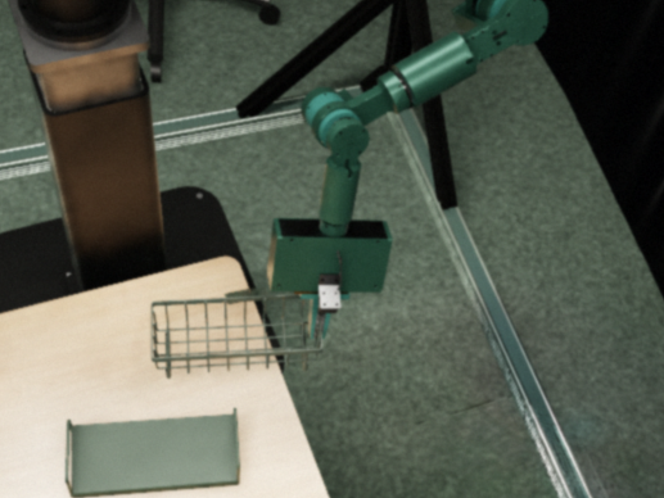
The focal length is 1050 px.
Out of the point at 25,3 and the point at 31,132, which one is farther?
the point at 31,132

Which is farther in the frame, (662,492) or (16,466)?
(662,492)

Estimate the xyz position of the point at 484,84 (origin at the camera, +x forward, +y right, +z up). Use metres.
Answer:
(2.811, 0.411, 0.443)

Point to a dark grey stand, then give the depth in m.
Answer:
(195, 453), 1.472 m

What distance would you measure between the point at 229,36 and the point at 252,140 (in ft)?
1.200

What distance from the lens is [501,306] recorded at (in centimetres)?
235.9

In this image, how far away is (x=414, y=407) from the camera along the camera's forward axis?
226.0cm

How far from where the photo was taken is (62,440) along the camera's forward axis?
4.897ft

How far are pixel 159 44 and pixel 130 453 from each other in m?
1.466

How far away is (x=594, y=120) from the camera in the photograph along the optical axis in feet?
8.752

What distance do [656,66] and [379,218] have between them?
734 mm

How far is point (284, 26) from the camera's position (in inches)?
113.34

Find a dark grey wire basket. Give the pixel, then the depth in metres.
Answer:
(274, 351), 1.402 metres

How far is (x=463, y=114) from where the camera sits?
2743 mm

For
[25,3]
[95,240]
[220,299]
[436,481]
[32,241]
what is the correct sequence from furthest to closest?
[436,481]
[32,241]
[95,240]
[220,299]
[25,3]

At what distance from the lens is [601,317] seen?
2420 mm

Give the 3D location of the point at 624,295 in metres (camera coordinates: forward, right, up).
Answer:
(2.458, 0.694, -0.111)

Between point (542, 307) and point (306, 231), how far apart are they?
47.93 inches

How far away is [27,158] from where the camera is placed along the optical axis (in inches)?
98.50
